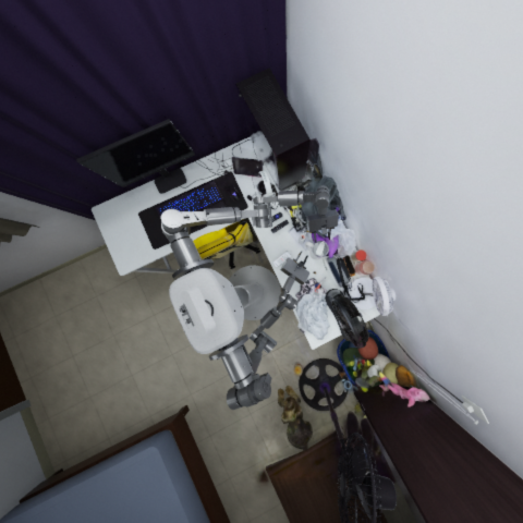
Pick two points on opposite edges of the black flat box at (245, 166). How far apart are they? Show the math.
Physical size ≈ 21.9 cm
Endpoints: (232, 165), (262, 168)
Size in the image = √((262 − 232)² + (168 − 165)²) = 30 px
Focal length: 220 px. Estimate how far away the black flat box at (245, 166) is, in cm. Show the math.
Distance from the camera = focal length × physical size ÷ size in the image = 220 × 21.9 ÷ 30 = 160.6 cm
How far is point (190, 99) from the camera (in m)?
1.247
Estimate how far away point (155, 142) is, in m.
1.270
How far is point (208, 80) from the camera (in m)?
1.177
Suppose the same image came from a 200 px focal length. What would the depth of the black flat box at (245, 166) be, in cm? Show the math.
Distance from the camera = focal length × physical size ÷ size in the image = 200 × 21.9 ÷ 30 = 146.0 cm
